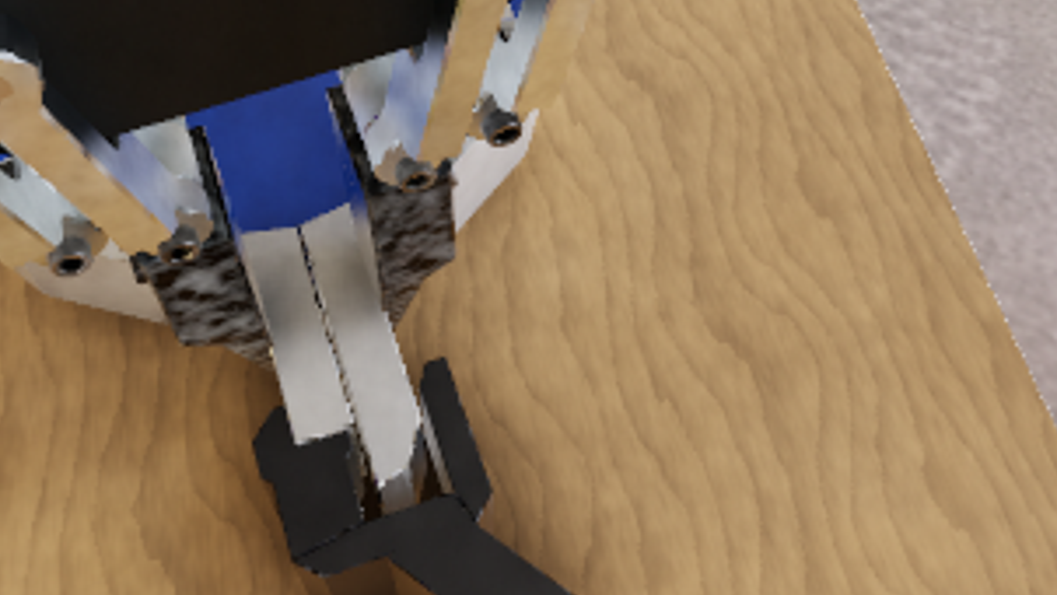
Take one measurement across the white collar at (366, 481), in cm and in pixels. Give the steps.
Physical span ≈ 3.2 cm
Endpoints: (283, 528), (468, 424)
Span in pixels = √((468 - 283)² + (528 - 424)²) = 212 px
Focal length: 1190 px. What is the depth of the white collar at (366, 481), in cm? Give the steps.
Distance = focal length · physical span / span in pixels = 1190 · 3.2 / 212 = 18.0 cm
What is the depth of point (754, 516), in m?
0.206
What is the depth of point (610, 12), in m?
0.271
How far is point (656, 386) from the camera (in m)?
0.220
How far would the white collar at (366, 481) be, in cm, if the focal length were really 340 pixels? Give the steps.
Distance = focal length · physical span / span in pixels = 340 · 3.2 / 212 = 5.1 cm
